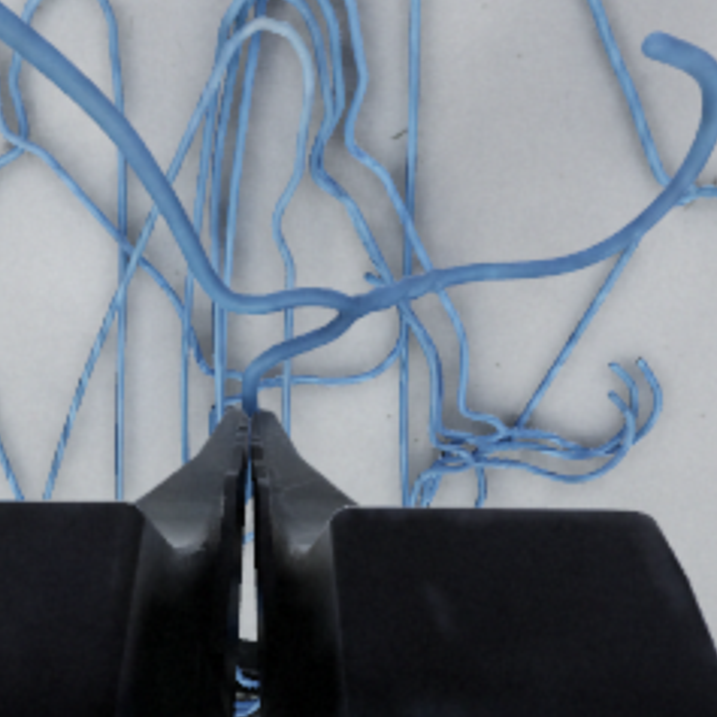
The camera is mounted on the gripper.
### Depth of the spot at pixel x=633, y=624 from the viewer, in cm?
around 3.3 centimeters

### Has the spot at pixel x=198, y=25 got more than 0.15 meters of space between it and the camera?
yes

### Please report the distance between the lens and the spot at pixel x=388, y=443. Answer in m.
around 0.330 meters

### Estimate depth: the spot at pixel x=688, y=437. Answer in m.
around 0.344 meters

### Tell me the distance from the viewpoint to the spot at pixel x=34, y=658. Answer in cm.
around 2.7 centimeters

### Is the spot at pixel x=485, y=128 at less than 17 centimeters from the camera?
no

